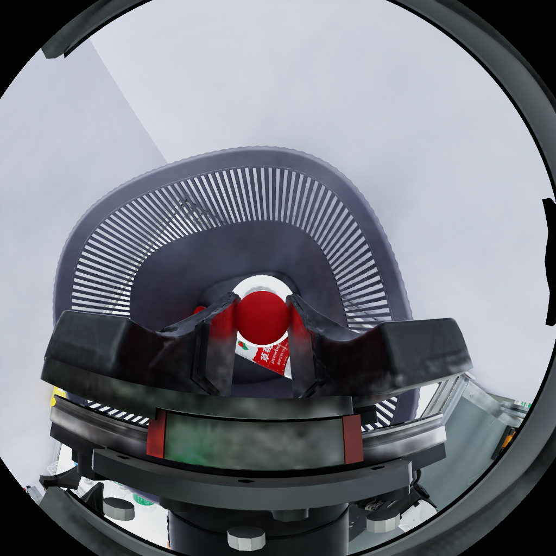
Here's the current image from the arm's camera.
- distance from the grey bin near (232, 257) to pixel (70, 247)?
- approximately 21.9 cm
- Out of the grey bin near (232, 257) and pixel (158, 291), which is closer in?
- pixel (158, 291)
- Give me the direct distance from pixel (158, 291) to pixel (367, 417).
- approximately 28.7 cm
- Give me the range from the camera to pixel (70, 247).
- approximately 12.9 cm
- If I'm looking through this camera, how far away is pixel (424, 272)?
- approximately 23.7 cm
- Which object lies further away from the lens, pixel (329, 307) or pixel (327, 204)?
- pixel (329, 307)
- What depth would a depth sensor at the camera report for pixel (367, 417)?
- approximately 6.8 cm
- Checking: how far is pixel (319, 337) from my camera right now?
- approximately 7.9 cm
